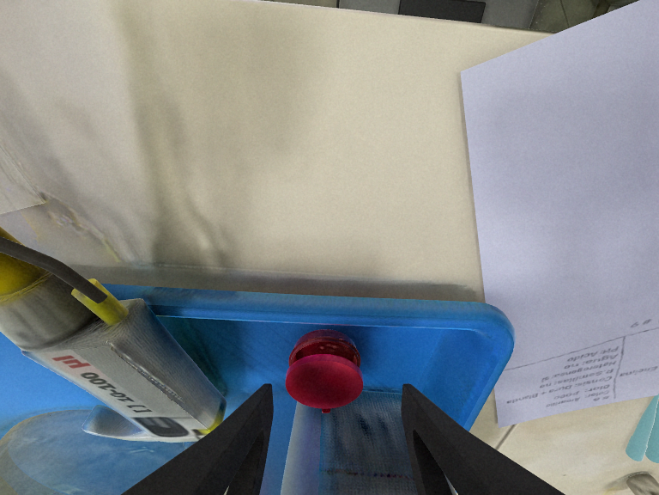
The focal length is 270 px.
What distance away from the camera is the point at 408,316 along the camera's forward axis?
103 millimetres

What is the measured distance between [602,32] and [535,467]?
0.937 feet

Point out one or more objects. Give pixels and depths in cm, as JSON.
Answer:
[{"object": "micropipette", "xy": [117, 345], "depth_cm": 8.3}]

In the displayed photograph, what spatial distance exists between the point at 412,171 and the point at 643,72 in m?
0.074

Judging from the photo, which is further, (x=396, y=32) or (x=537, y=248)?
(x=537, y=248)

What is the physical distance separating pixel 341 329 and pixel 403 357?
0.040 meters

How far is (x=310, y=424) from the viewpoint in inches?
5.26

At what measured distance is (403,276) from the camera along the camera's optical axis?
122mm

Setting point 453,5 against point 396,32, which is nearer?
point 396,32

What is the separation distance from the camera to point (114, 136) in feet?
0.305

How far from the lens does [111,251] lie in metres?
0.115

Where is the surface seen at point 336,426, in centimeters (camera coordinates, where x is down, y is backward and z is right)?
(8.8, -13.3, 0.4)

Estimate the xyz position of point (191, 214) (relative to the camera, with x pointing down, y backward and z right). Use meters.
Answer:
(-0.013, -0.107, -0.055)

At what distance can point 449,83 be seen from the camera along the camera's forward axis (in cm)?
8.6

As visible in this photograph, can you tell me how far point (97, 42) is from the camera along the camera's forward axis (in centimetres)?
8.0

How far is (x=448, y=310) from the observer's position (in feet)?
0.345

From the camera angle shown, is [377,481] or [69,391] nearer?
[377,481]
